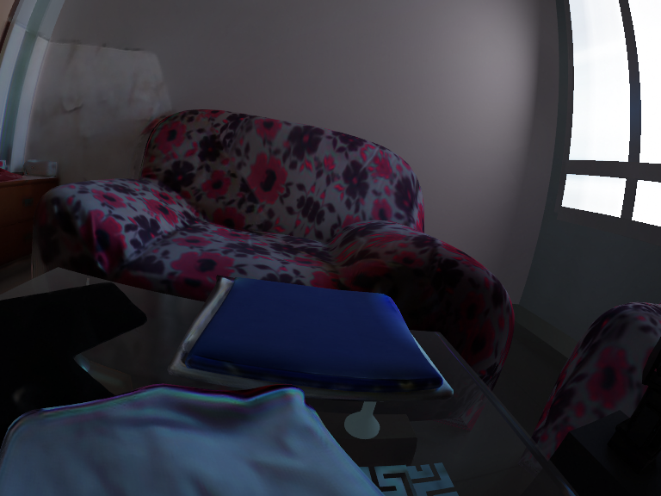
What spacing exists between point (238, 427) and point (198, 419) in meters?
0.027

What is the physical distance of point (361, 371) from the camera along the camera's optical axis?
264mm

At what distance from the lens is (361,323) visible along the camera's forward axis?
0.366m

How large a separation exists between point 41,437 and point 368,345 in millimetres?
305

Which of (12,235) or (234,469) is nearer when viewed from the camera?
(234,469)

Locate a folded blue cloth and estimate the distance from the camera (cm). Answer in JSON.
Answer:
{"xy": [382, 347], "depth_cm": 31.3}

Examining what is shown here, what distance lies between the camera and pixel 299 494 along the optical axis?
0.424ft

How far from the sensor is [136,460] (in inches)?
4.69

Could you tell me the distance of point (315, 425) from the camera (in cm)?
19.1

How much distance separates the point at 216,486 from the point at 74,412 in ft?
0.360

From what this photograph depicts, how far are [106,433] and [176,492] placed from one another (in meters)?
0.061

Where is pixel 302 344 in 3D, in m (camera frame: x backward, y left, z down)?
(-0.293, 0.028, 0.095)

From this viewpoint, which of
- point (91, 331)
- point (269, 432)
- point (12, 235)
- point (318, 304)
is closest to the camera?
point (269, 432)

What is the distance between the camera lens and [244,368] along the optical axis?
0.238 m

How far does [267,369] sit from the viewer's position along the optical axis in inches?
9.53

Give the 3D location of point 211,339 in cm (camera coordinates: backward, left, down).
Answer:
(-26.5, 11.2, 8.6)

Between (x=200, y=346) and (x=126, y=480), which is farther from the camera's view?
(x=200, y=346)

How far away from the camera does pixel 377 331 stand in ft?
1.142
